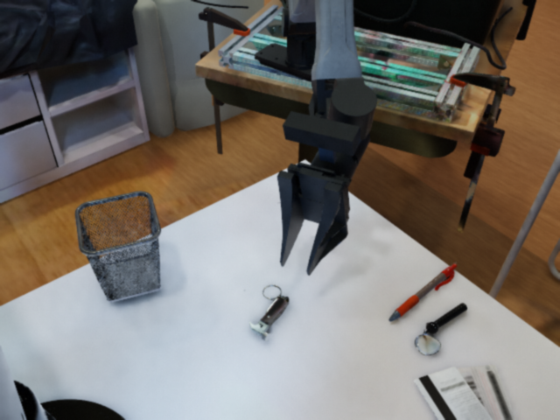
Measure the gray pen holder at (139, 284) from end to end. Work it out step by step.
Physical span ≈ 13.7 cm
Edges: (111, 196), (131, 297)
Span in pixels = sqrt((131 - 111)^2 + (297 - 196)^2) = 103 px
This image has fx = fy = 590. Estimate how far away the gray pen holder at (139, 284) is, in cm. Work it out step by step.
Distance = focal length * physical span / span in pixels = 590 * 13.7 / 103 = 78.5 cm
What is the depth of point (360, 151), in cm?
79.0
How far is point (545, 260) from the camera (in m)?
1.853
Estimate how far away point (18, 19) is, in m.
1.761
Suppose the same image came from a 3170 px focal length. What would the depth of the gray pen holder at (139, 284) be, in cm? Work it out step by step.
Distance = focal length * physical span / span in pixels = 3170 * 13.7 / 103 = 421.6 cm
